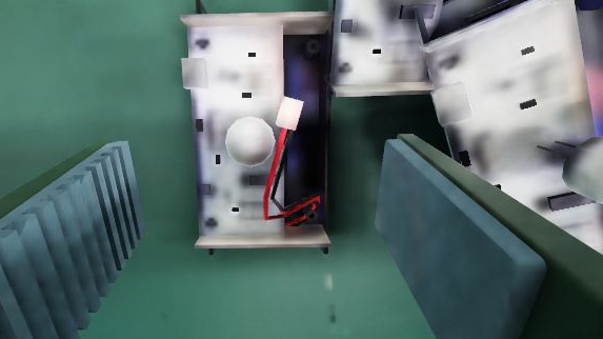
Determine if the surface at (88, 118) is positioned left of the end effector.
Yep
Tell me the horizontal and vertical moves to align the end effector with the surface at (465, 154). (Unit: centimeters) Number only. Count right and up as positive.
5.4, 0.5
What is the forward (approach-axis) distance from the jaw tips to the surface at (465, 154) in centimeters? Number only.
1.0
